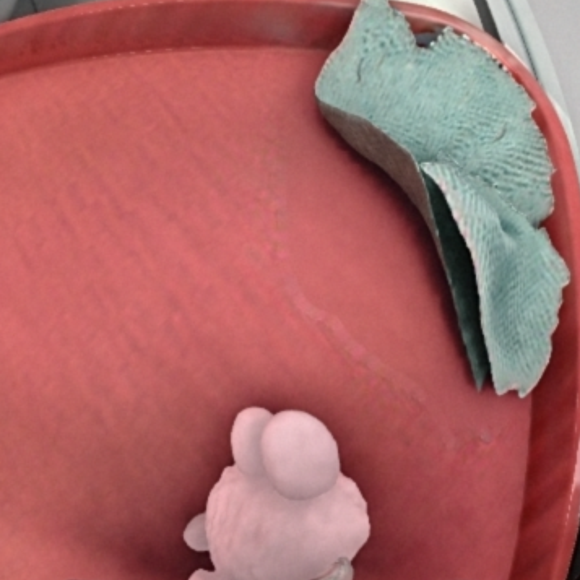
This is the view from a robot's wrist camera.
(1) Camera-to-spot at <455, 471> range in cm? Round it. Tell me briefly.
Solution: Approximately 12 cm.
(2) Camera-to-teal cloth seen at <497, 173> range in cm? Round it. Tell me briefly.
Solution: Approximately 13 cm.
(3) Camera-to-spot at <156, 116> range in cm? Round it. Tell me briefly.
Solution: Approximately 12 cm.
(4) Camera-to-spot at <337, 234> range in cm? Round it. Tell me briefly.
Solution: Approximately 13 cm.
